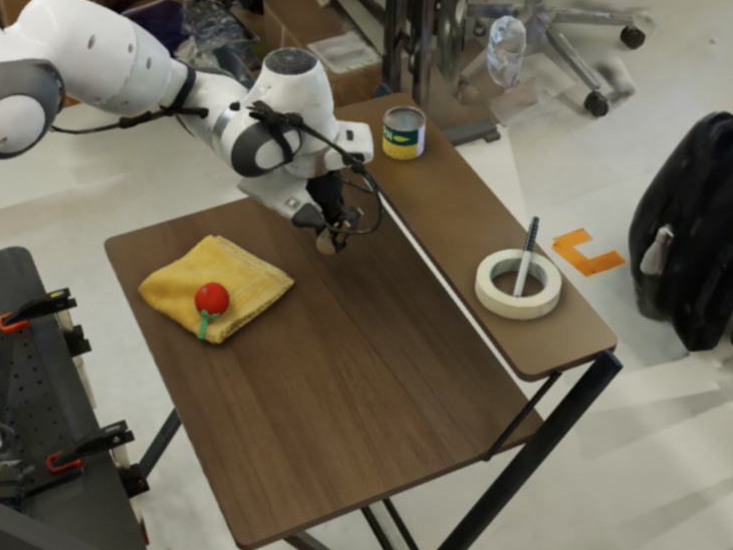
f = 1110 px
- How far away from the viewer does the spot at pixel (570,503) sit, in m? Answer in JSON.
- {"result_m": 2.27}
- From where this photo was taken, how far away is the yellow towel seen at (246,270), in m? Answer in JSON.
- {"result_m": 1.71}
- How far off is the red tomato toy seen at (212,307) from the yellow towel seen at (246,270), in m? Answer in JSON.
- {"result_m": 0.12}
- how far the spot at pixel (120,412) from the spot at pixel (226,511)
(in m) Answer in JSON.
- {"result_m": 1.07}
